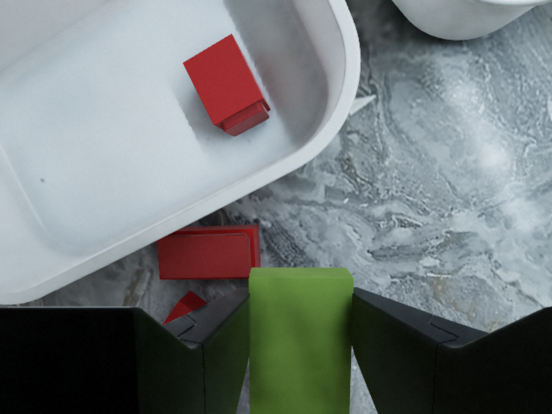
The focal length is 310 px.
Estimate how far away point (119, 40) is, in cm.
21.0
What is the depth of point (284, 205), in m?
0.21
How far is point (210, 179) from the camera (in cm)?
21.2
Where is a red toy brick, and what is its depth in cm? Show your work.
Position in the image: (229, 112)
Edge pixels: (201, 101), (254, 75)
Size in the image = sqrt((254 - 201)^2 + (101 - 75)^2) = 59 px
Physical size: about 3.2 cm
Depth = focal length * physical size / size in the image = 310 * 3.2 / 59 = 16.8 cm
